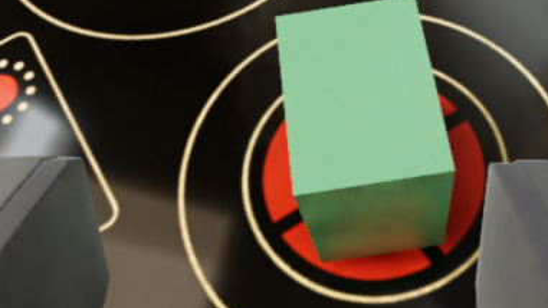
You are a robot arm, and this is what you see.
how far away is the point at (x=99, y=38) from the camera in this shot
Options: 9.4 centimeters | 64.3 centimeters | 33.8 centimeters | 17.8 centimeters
17.8 centimeters
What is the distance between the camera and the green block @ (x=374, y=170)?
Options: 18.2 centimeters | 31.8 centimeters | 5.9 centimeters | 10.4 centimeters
10.4 centimeters
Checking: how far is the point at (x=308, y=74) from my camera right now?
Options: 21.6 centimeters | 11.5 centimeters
11.5 centimeters
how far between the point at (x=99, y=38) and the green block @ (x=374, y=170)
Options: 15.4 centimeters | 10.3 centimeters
10.3 centimeters
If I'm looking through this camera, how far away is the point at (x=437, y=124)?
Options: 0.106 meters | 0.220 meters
0.106 meters
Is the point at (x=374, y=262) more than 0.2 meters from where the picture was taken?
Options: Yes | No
No
